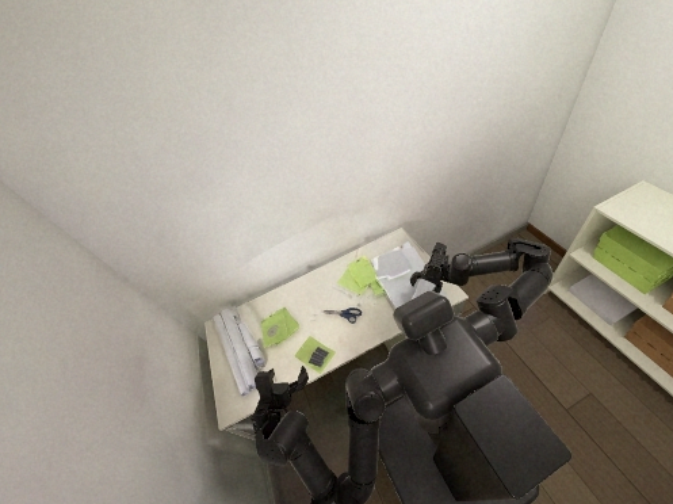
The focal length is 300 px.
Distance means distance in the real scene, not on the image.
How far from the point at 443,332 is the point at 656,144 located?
1.630m

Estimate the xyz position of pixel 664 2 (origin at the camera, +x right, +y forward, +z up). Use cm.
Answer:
(141.6, 115.6, 107.7)

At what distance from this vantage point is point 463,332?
33.10 inches

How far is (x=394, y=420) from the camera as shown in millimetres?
1574

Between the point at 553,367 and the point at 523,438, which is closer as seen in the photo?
the point at 523,438

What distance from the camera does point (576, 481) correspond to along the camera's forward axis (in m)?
1.511

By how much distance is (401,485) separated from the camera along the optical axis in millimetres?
1413

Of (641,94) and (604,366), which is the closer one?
(641,94)

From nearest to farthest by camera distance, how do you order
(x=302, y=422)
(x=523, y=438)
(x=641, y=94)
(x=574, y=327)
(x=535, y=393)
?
(x=523, y=438), (x=302, y=422), (x=641, y=94), (x=535, y=393), (x=574, y=327)

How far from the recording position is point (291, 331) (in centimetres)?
144.6

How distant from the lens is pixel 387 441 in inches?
60.15

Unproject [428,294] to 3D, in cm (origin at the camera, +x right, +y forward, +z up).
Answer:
(27.0, 85.6, -11.9)

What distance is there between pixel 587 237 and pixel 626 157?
47.8 centimetres

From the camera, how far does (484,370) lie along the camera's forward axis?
76.6 cm

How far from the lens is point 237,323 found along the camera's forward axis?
1.535 meters

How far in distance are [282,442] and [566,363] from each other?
188.1cm

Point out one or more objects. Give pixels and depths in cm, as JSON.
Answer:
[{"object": "green packet", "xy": [271, 333], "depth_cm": 145.4}, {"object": "long thin white paper roll", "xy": [244, 389], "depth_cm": 130.2}]

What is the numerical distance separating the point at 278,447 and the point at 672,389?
2117mm
